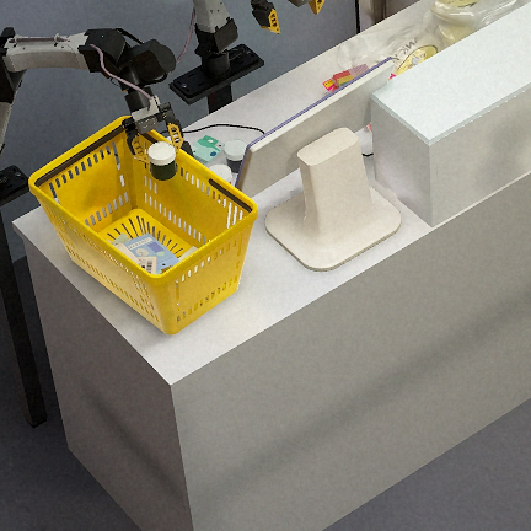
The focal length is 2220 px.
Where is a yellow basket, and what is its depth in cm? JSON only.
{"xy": [203, 208], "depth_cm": 455.7}
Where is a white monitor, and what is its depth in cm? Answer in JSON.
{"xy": [332, 223], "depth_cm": 457.0}
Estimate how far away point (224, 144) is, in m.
4.871
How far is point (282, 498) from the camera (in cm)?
486.5
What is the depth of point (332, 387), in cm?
473.9
